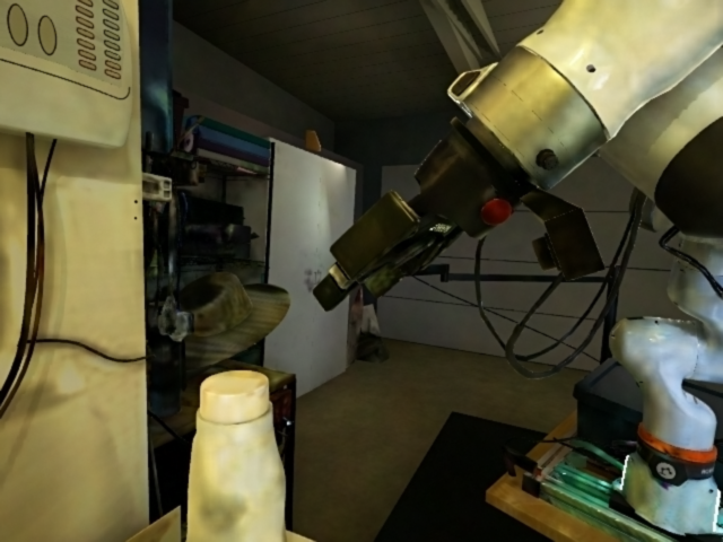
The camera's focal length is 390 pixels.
**Question:** Say the depth of the white bottle located at x=224, y=465.
**Answer:** approx. 33.5 centimeters

**Question:** what depth is the surface at x=497, y=131 at
**Answer:** approx. 24.1 centimeters

**Question:** camera to the surface at x=49, y=10 distance pls
**Answer:** approx. 35.6 centimeters

